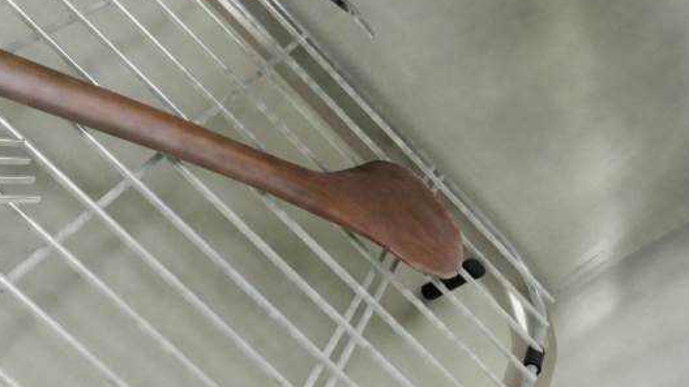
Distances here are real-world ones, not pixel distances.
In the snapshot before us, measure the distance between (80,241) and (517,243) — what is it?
0.871 feet

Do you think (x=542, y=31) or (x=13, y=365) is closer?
(x=13, y=365)

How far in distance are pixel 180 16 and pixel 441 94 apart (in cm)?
14.0

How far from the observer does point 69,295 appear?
32.8 centimetres

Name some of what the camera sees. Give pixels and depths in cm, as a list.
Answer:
- brown wooden cooking spoon (427,237): 42.6 cm

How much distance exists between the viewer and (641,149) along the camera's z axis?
18.97 inches

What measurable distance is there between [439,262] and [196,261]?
10.8 centimetres

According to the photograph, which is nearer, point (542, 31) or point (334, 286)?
point (334, 286)

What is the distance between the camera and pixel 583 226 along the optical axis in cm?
50.6

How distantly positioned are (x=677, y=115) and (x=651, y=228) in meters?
0.062

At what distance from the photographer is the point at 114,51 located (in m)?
0.368

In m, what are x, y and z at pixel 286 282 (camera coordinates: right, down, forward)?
(-0.025, 0.039, 0.408)

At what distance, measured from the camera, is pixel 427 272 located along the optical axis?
15.70 inches

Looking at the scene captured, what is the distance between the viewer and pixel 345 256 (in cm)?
44.9

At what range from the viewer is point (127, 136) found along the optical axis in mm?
335

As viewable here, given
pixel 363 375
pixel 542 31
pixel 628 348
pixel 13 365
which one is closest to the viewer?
pixel 13 365

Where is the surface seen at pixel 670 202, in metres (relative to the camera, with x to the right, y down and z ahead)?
(0.174, 0.005, 0.479)

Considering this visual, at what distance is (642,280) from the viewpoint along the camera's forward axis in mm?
477
